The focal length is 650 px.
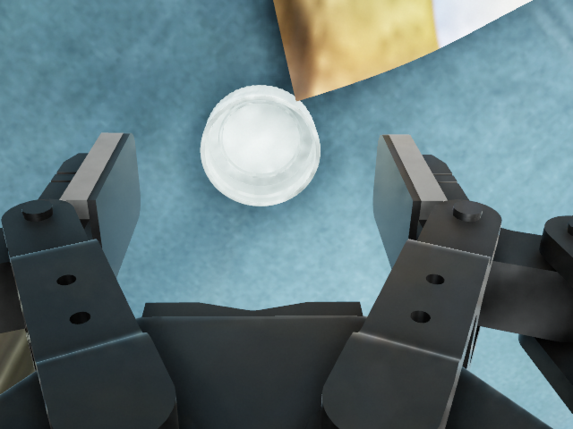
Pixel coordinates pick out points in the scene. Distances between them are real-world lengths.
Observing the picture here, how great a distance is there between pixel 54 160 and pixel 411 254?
133 millimetres

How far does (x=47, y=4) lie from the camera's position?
0.560 feet

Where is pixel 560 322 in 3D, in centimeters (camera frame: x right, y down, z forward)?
(4.7, 1.9, 11.2)

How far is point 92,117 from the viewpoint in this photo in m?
0.186

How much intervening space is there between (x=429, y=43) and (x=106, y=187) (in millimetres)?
91

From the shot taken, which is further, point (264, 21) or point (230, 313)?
point (264, 21)

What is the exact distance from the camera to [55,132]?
0.616 feet

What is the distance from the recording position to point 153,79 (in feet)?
0.595

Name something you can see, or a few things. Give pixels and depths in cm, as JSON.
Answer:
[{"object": "white cap", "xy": [253, 146], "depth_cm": 19.0}]

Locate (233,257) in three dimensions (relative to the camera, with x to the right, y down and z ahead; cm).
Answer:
(-1.7, 1.4, 21.0)

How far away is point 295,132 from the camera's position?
0.617 ft

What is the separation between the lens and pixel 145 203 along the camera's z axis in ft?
0.655

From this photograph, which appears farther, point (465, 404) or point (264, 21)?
point (264, 21)

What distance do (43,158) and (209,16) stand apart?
0.214 feet

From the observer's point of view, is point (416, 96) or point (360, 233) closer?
point (416, 96)

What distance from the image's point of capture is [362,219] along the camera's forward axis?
0.205 meters

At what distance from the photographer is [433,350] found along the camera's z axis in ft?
0.245

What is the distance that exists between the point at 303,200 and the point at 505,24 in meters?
0.076
